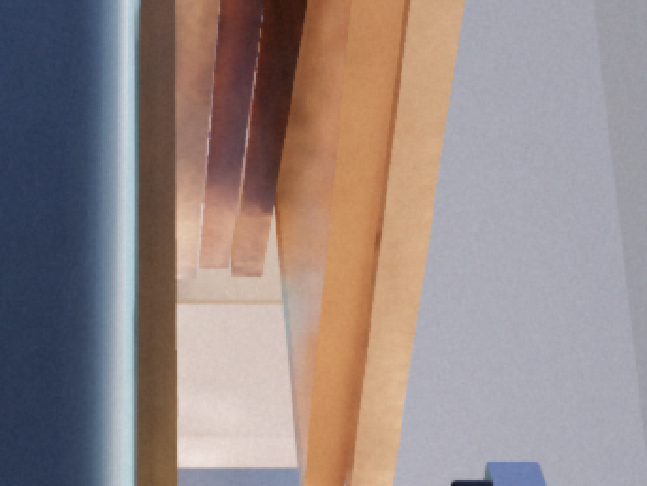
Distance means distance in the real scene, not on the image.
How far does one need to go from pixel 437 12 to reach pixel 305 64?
88mm

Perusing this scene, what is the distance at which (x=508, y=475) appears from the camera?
0.415ft

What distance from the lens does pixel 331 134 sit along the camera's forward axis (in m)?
0.33

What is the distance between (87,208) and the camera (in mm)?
167

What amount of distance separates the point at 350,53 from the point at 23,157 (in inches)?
5.60

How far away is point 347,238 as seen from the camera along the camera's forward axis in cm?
33.4

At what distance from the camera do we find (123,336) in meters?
0.17

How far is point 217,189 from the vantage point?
1.495 feet

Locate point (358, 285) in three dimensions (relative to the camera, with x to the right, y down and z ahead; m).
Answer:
(0.007, 0.009, 0.343)

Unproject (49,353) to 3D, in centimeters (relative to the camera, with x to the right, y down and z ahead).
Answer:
(-2.8, 1.1, 16.1)

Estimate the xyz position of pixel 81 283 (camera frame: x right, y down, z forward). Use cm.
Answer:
(-2.5, 0.4, 16.4)

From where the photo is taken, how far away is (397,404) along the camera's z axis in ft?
1.20

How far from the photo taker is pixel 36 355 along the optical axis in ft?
0.53

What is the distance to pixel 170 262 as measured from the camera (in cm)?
23.2

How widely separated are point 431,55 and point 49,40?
14.0 cm
